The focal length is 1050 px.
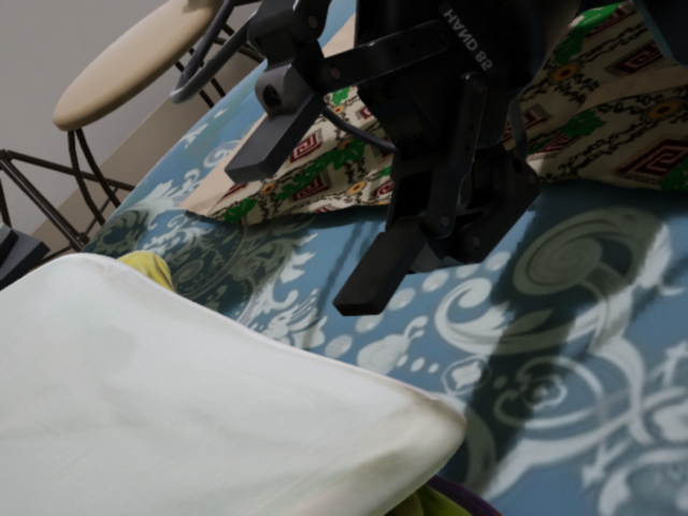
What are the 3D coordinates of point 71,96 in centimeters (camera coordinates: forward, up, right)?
(122.0, 18.8, -31.6)

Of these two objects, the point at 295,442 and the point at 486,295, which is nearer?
the point at 295,442

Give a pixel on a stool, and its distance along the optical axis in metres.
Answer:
[99, 80], 1.186 metres

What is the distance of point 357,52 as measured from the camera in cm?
36.9

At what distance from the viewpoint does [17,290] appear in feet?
1.578

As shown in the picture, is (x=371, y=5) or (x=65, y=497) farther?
(x=371, y=5)

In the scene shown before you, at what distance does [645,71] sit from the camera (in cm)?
53.4

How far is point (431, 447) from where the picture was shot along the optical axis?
264 millimetres

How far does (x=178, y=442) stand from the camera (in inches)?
12.13

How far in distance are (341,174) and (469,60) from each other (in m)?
0.263

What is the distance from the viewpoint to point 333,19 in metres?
0.941

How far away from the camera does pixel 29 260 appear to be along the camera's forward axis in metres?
0.969

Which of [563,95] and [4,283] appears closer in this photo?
[563,95]

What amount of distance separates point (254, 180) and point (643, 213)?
0.190 metres

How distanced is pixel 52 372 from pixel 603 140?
275 mm

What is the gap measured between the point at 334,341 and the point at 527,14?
0.204 meters

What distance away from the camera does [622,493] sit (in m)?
0.345

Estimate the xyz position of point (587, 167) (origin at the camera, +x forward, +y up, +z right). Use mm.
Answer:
(491, 42, 114)
